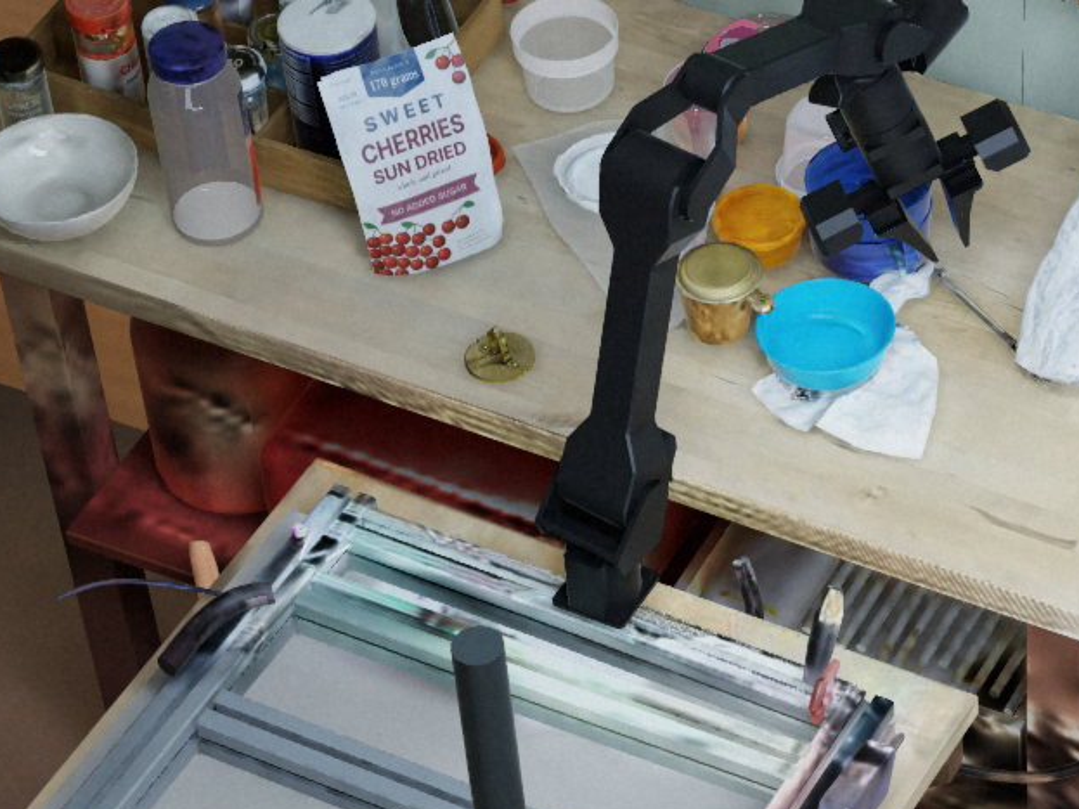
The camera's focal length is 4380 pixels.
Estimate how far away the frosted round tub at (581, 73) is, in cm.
381.1
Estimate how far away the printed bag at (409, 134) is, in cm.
376.6
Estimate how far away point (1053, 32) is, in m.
3.773
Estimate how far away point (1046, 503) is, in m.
3.503
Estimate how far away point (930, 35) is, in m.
3.427
